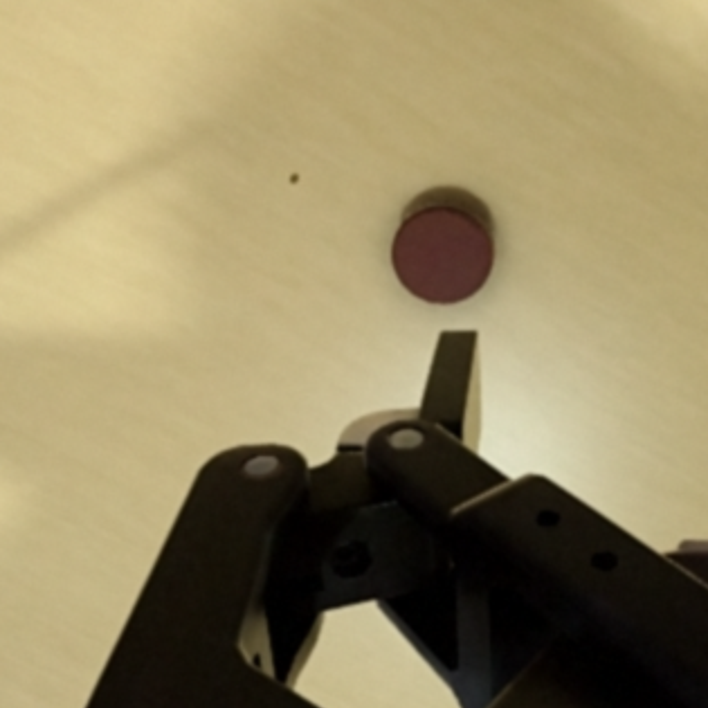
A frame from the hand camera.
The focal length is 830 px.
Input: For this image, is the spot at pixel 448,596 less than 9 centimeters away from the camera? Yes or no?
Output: No.
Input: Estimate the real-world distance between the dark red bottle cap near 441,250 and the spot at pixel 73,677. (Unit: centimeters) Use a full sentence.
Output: The straight-line distance between the dark red bottle cap near 441,250 and the spot at pixel 73,677 is 28.6 centimeters.
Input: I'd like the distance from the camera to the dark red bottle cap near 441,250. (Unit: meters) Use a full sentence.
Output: The z-distance from the camera to the dark red bottle cap near 441,250 is 0.321 meters.
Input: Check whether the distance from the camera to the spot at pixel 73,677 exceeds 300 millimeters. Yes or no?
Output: Yes.
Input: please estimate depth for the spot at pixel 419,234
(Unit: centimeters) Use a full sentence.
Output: The distance between the lens and the spot at pixel 419,234 is 32.1 centimeters.
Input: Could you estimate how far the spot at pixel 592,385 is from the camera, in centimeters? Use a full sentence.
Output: The spot at pixel 592,385 is at a depth of 34.0 centimeters.
